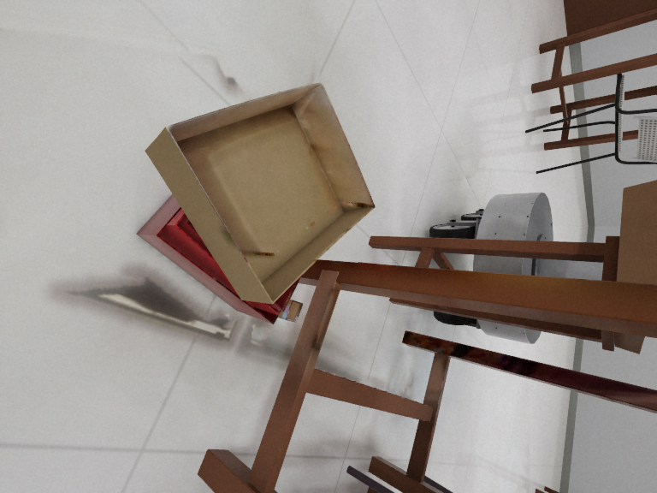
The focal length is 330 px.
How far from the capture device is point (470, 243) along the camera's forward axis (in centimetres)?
79.4

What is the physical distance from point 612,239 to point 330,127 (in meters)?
0.568

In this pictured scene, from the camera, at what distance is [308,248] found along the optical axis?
58.3 cm

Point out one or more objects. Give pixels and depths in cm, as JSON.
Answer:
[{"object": "red box", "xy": [211, 284], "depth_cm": 55.9}, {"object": "empty cardboard box", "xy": [283, 198], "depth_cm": 57.9}]

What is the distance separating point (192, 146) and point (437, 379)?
3.251 ft

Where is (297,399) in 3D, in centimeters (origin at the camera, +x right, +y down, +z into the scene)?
(-5.5, 26.7, 57.7)

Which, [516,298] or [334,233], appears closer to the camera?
[516,298]

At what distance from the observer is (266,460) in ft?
1.828

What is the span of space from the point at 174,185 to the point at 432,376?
0.986 m

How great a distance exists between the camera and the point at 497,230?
1.057 meters

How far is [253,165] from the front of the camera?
537 millimetres

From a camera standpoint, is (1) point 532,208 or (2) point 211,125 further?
(1) point 532,208

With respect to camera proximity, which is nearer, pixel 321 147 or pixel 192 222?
pixel 192 222

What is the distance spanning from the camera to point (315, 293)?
65.9cm

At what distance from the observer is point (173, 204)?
0.515 metres

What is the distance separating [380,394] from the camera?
0.800 metres

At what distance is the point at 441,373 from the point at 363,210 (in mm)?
691

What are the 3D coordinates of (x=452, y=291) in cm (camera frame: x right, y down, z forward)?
(18.3, 6.6, 48.7)
